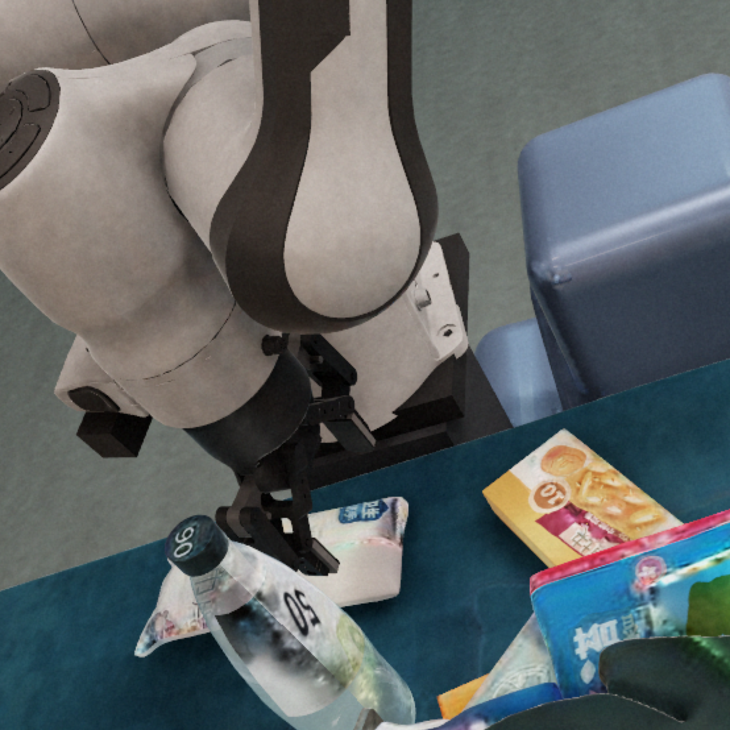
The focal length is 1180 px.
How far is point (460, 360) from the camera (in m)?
0.930
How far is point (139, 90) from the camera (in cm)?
52.8
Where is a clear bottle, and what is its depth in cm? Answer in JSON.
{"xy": [302, 634], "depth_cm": 62.9}
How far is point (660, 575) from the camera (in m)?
0.607
